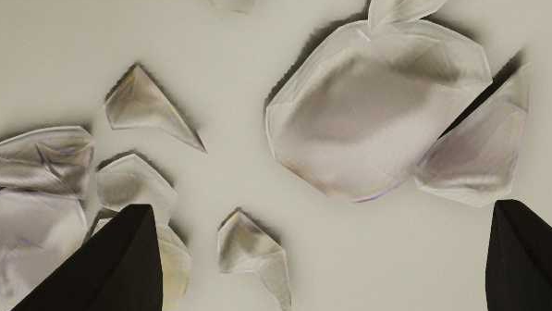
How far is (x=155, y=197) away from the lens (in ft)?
0.81

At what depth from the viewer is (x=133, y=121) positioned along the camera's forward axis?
0.765 feet

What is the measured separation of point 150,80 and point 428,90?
68 millimetres

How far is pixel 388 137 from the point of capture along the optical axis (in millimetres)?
226

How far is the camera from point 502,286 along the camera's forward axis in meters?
0.11

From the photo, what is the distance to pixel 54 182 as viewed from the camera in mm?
240

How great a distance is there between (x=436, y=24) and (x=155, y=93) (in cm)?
7.0

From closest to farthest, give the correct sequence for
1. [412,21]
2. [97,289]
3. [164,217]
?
[97,289], [412,21], [164,217]

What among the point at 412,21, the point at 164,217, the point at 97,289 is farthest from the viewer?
the point at 164,217

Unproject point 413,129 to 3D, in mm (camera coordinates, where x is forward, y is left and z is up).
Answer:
(225, -34, 6)

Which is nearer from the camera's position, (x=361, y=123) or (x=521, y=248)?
(x=521, y=248)

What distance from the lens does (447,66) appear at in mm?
216

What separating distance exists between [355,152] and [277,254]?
0.05 metres

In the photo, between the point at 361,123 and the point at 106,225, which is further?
the point at 361,123

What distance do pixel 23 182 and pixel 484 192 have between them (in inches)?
4.62

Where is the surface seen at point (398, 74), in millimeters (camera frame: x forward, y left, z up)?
(220, -29, 19)

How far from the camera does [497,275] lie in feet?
0.36

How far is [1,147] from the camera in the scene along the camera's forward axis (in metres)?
0.24

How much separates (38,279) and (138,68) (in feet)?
0.24

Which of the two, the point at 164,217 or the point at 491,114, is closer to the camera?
the point at 491,114

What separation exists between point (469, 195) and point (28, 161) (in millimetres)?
111

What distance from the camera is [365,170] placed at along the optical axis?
22.9cm

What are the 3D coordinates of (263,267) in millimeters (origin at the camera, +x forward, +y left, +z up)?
(263, 4, -32)
